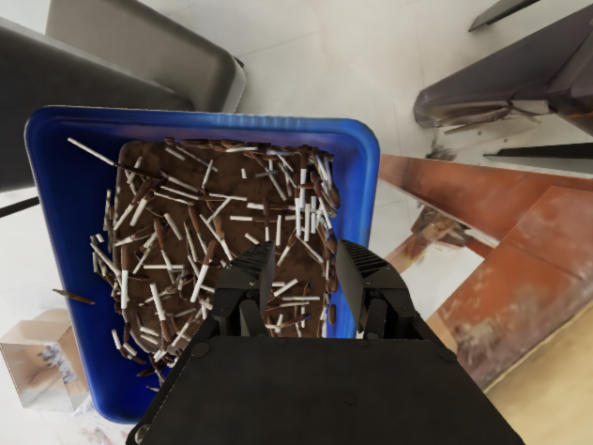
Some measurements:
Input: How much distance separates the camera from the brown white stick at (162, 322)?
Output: approximately 25.6 cm
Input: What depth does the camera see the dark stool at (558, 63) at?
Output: approximately 38.8 cm
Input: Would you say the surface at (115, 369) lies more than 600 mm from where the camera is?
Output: no
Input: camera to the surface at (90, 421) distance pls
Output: approximately 137.9 cm
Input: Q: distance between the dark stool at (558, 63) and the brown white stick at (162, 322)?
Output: approximately 65.2 cm
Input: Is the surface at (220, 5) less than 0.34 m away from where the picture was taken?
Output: no
